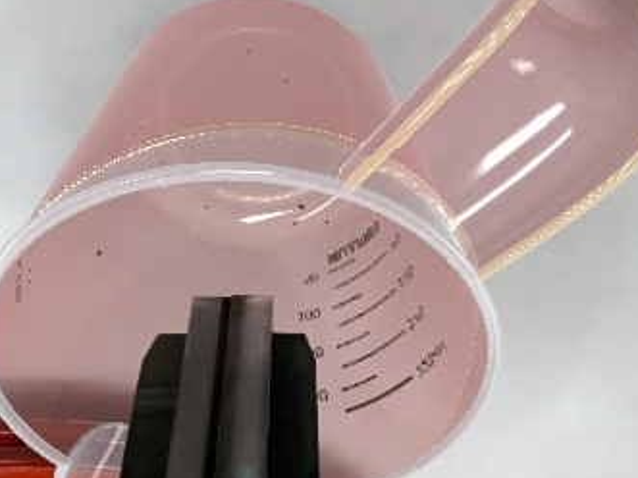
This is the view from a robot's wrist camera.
Need depth of the translucent pink plastic cup at <72, 297> from the camera.
13.7 centimeters
What depth would a depth sensor at the camera report for the spot at pixel <513, 428>?
26.1 centimeters
Estimate the camera's range to the spot at pixel <315, 388>.
9.6 centimeters
Let me know the depth of the spot at pixel <207, 361>.
9.5 centimeters
